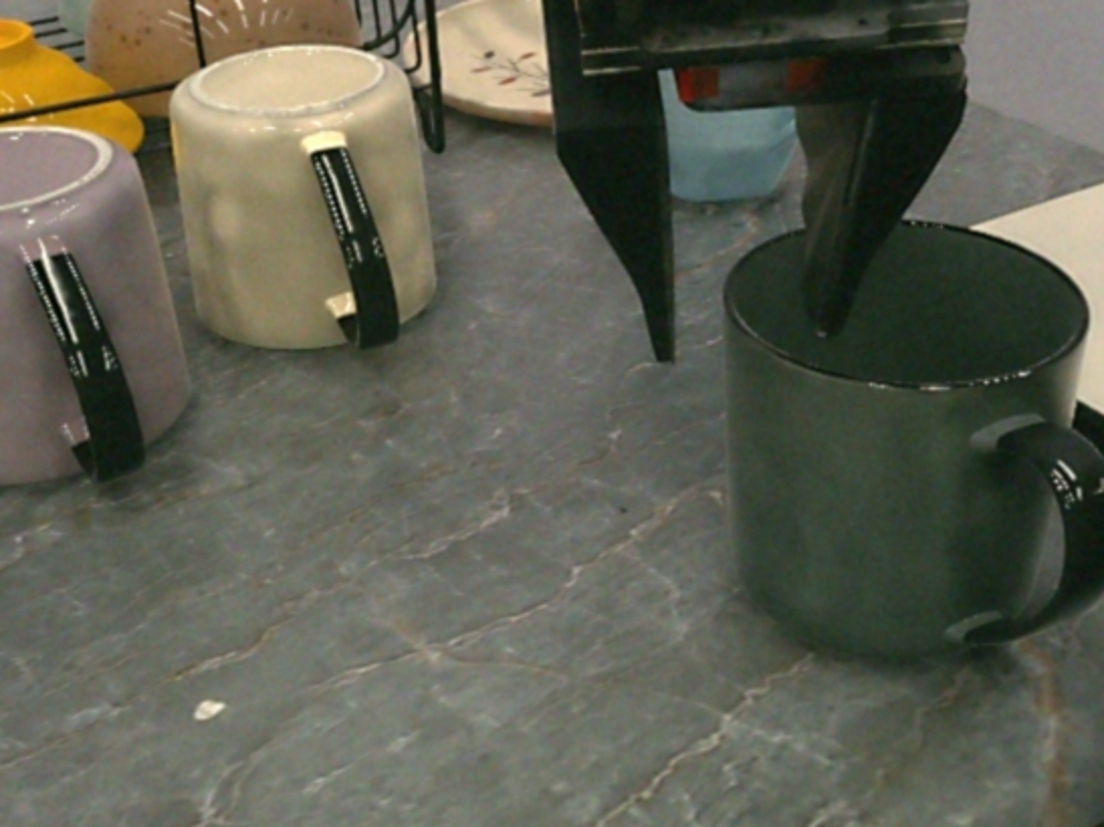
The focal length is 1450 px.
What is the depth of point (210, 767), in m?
0.347
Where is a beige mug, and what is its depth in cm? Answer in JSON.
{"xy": [321, 263], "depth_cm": 50.2}
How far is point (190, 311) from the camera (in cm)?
54.6
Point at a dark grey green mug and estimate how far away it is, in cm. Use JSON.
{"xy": [897, 454], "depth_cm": 33.5}
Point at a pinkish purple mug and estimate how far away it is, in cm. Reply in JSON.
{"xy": [23, 307], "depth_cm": 42.3}
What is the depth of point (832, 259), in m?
0.339
